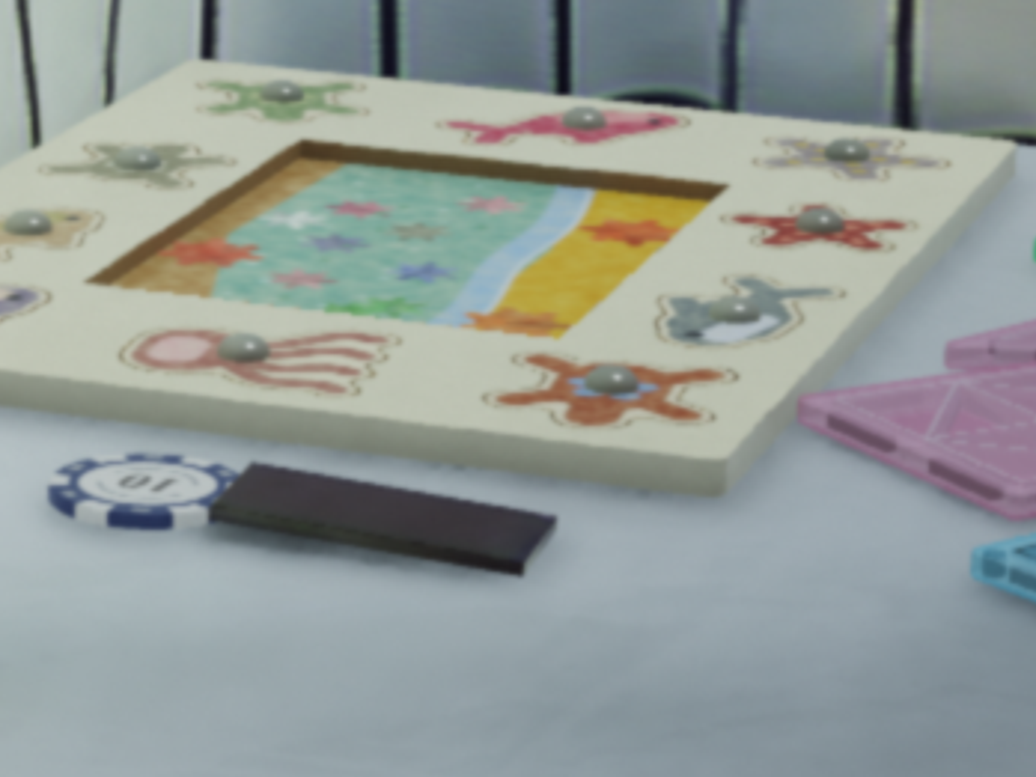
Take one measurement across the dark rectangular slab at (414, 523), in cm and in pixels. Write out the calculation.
Real size ≈ 6.4 cm
Edges: (226, 490), (544, 547)
Size in pixels = √((544 - 226)² + (547 - 490)²) = 323 px
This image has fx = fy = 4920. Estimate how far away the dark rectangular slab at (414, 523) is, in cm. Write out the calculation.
Depth = focal length · real size / size in pixels = 4920 · 6.4 / 323 = 97.5 cm
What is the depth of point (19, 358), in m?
1.05
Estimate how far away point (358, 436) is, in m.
1.01
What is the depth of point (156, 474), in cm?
98.4
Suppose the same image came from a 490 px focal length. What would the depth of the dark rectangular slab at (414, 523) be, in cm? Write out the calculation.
Depth = focal length · real size / size in pixels = 490 · 6.4 / 323 = 9.7 cm
